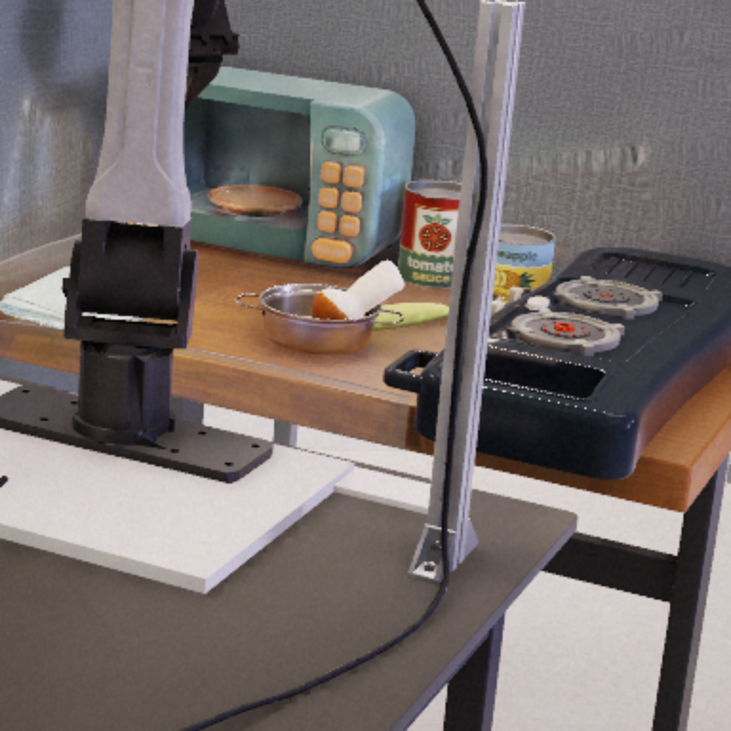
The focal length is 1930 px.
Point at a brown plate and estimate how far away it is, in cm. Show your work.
Location: (269, 200)
Edge pixels: (211, 200), (302, 200)
Apparent size = 302 - 211 = 91 px
True size ~ 8.7 cm
Depth = focal length * true size / apparent size = 1930 * 8.7 / 91 = 184.5 cm
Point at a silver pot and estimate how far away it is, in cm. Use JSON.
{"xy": [286, 318], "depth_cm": 150.6}
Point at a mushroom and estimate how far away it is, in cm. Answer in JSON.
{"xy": [326, 301], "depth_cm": 151.3}
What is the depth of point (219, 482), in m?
1.244
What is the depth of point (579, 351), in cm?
143.1
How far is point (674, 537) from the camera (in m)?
2.967
